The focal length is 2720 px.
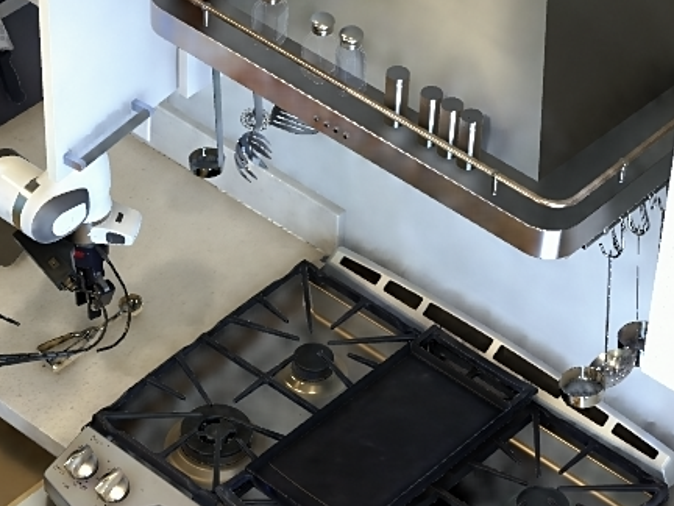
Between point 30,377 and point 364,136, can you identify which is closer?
point 364,136

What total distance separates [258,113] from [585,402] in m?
0.735

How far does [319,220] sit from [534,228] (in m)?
1.161

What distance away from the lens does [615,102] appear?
369.8cm

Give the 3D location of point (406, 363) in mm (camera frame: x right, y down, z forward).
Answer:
(112, 178, 4410)

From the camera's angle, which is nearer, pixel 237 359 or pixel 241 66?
pixel 241 66

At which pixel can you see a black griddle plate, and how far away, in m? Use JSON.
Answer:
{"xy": [372, 463], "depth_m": 4.242}

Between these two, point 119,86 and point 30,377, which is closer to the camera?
point 119,86

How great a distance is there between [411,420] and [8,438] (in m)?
0.732

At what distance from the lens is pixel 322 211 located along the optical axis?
15.248 ft

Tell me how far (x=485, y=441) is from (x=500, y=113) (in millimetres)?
834

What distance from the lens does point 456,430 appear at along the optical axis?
4301 millimetres

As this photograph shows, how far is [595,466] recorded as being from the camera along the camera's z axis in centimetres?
433.5

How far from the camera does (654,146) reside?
3674mm

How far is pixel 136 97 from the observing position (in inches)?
162.69

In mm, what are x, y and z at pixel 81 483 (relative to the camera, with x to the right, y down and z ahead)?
(-400, 361, 4270)

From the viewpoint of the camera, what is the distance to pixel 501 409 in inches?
170.84

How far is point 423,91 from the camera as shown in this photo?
361.4cm
